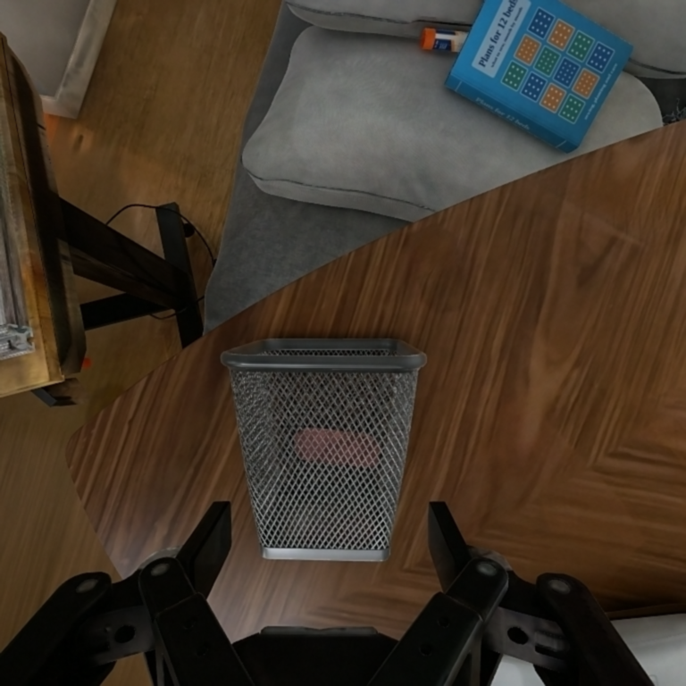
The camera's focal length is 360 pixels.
(1) Is point [493, 184] nearer the camera than point [166, 636], or is it the reverse?
Solution: point [166, 636]
(2) Tell me the distance from the viewpoint to the grey mesh penholder at [364, 535]. Measure in m.
Solution: 0.203 metres
(3) Assess if the orange capped glue stick at [447, 43] is at a larger distance from the camera than point [488, 666]. Reply YES or NO.
Solution: YES
(4) Tell me the distance from the viewpoint to point [196, 129]. Measure in m.
Solution: 1.374 metres
(5) Distance of point [323, 193] from the lens? Measure in m.
Solution: 0.667 metres
(6) Let me know the depth of point [246, 681]. Measure in m.
Solution: 0.072 metres
